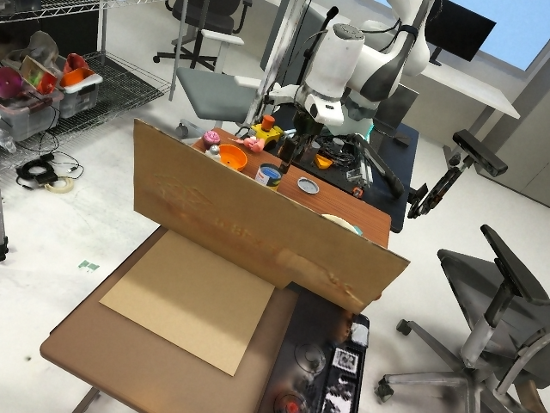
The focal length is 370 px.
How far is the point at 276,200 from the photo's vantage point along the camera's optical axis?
28.43 inches

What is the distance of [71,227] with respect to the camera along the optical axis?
5.240ft

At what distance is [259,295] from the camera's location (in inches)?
34.41

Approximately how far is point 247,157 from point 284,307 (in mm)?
438

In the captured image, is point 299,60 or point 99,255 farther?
point 299,60

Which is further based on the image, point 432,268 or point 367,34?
point 432,268

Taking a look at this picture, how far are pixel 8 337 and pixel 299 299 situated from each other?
100.5 centimetres

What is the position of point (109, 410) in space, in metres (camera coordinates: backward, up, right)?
(-1.147, -0.630, -0.511)

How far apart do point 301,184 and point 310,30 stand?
107.4cm

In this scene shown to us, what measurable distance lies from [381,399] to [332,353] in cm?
89.2

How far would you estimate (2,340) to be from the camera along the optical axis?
118.8 centimetres

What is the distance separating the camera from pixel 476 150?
1.046m

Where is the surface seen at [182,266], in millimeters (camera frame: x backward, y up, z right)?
(-859, -138, -214)

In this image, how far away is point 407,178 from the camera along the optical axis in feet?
4.794

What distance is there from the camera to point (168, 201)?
861mm

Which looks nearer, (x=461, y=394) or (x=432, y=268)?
(x=461, y=394)

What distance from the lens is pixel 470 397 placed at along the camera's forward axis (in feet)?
4.727
